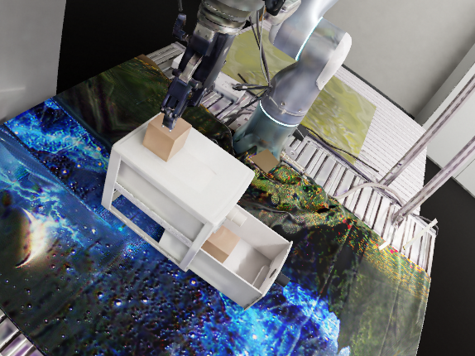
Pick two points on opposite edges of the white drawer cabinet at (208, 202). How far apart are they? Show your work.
Real size ≈ 25.7 cm
Endpoints: (168, 258), (239, 160)
Size in pixels = √((239 − 168)² + (258 − 160)²) = 121 px
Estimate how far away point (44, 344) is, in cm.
54.4
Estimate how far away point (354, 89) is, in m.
1.895
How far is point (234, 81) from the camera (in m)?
1.254
